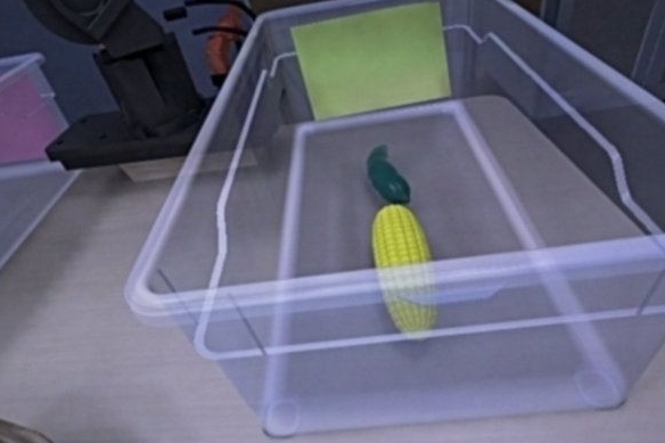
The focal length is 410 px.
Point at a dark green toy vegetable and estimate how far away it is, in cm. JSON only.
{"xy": [388, 189], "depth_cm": 27.9}
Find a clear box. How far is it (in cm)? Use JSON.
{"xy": [284, 214], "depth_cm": 29.9}
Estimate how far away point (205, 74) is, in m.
2.06
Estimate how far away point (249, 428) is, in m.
0.19
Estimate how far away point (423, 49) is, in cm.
35.7
